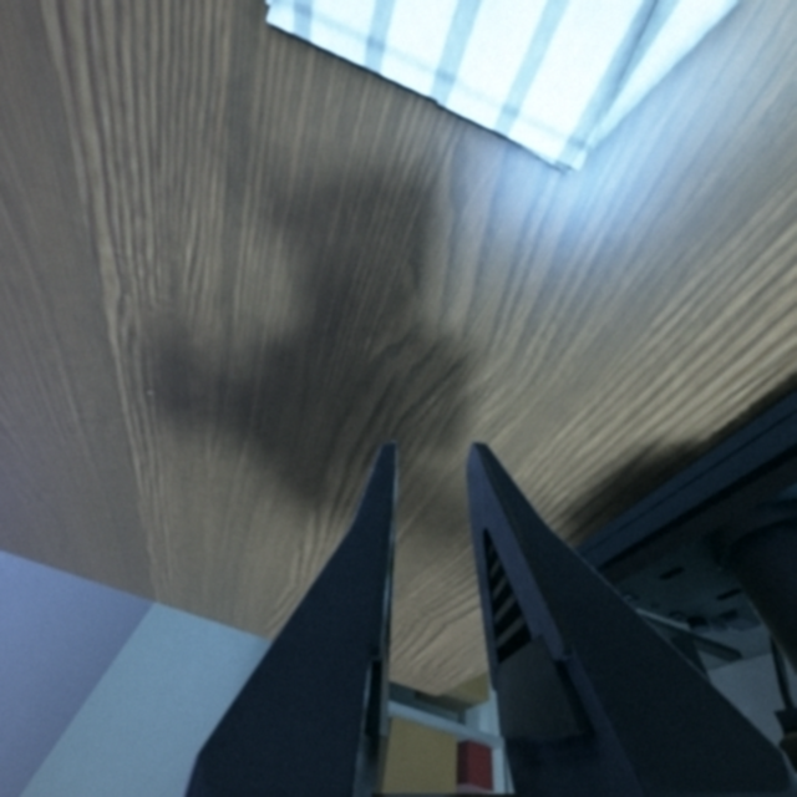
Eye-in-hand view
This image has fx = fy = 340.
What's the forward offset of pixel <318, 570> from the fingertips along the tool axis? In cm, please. 6.1 cm
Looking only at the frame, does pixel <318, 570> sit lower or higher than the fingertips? lower
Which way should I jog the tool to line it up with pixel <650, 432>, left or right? right
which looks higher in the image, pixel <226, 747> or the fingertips the fingertips
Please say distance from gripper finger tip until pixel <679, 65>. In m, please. 0.154 m
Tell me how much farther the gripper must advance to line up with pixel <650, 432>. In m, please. 0.061 m
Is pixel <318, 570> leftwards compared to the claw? yes
